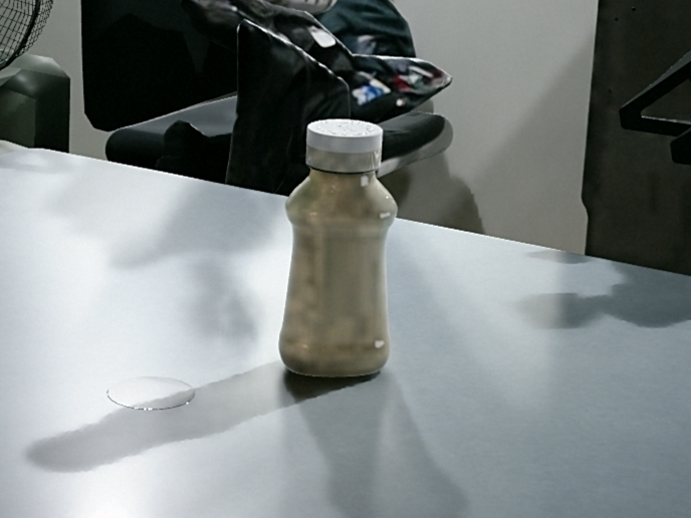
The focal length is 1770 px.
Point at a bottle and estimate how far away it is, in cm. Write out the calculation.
Position in the image: (348, 264)
Opposite edges: (333, 376), (342, 171)
Apparent size = sqrt((342 - 333)**2 + (376 - 171)**2) = 205 px
True size ~ 11.4 cm
Distance = focal length * true size / apparent size = 1770 * 11.4 / 205 = 98.4 cm
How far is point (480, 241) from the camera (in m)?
1.229
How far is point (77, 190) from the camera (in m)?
1.316
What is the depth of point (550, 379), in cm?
98.2
